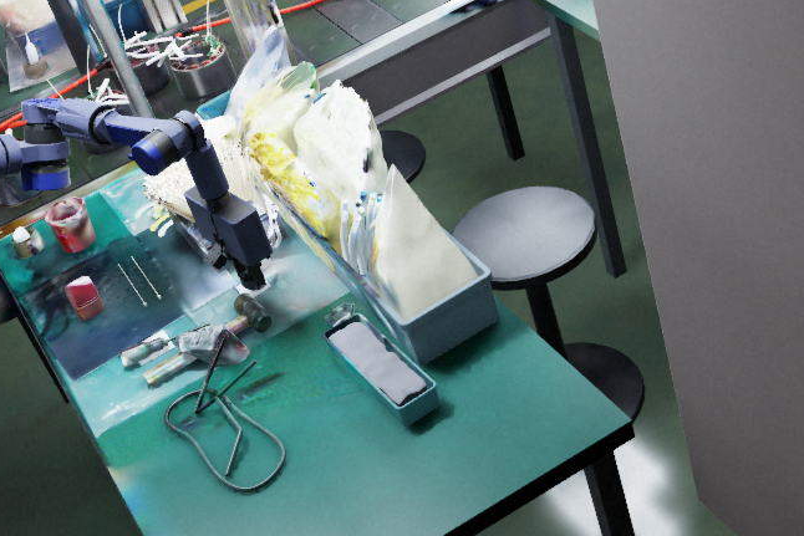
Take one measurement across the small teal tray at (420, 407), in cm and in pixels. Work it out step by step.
True size ~ 7.5 cm
Edge pixels: (364, 386), (400, 350)
Size in the image = sqrt((400 - 364)**2 + (386 - 350)**2) = 51 px
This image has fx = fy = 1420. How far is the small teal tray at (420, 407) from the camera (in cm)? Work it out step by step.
Depth = focal length * true size / size in the image = 1420 * 7.5 / 51 = 208.8 cm
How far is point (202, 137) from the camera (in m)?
2.065
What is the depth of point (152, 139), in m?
2.015
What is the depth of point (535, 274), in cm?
268.3
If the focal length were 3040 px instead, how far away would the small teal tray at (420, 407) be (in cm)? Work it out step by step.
Depth = focal length * true size / size in the image = 3040 * 7.5 / 51 = 447.1 cm
